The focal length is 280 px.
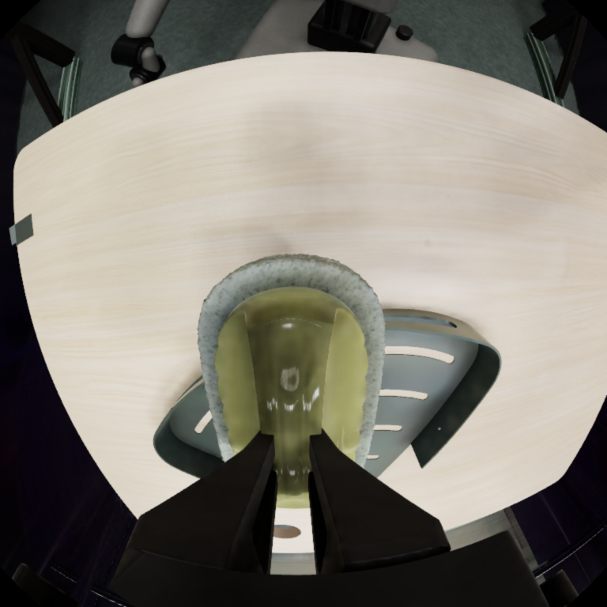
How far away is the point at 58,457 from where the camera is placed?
0.724 metres

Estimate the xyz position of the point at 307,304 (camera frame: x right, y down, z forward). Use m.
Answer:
(0.001, 0.000, 0.089)

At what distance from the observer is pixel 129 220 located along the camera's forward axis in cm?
17.6

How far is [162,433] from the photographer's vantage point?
210 mm

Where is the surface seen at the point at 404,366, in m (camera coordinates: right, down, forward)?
(0.081, 0.051, 0.209)

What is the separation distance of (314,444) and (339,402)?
3.2cm

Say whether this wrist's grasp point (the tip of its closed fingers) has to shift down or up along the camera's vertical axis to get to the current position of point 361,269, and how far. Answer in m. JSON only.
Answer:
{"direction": "up", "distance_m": 0.076}

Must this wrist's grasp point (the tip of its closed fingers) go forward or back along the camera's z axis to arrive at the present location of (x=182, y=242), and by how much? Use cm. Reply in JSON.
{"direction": "forward", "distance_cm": 7.4}

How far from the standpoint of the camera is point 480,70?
1.985 feet

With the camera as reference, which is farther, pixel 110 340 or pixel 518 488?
pixel 518 488

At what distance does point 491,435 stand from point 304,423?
0.289 meters

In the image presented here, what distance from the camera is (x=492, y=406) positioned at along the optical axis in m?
0.228

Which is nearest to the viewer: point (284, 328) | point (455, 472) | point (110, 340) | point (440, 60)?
point (284, 328)

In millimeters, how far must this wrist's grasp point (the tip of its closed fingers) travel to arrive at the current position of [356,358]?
40

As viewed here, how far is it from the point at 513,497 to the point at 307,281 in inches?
21.18

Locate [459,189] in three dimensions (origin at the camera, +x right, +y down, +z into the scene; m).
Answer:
(0.116, -0.085, 0.171)

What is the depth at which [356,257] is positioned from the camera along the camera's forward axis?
186mm

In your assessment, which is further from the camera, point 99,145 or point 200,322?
point 99,145

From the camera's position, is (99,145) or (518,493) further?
(518,493)

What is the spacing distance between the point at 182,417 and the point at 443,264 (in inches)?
10.13

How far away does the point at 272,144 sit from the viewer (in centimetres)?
16.4

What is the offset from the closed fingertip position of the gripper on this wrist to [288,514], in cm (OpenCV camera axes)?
(-1.5, 20.7, 16.4)

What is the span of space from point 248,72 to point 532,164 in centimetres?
24.2

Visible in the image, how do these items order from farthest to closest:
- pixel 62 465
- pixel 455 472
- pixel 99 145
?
pixel 62 465 → pixel 455 472 → pixel 99 145

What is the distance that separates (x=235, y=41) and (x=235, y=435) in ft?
3.483

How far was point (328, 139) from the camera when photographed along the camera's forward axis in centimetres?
16.3

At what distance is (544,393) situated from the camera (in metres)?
0.228
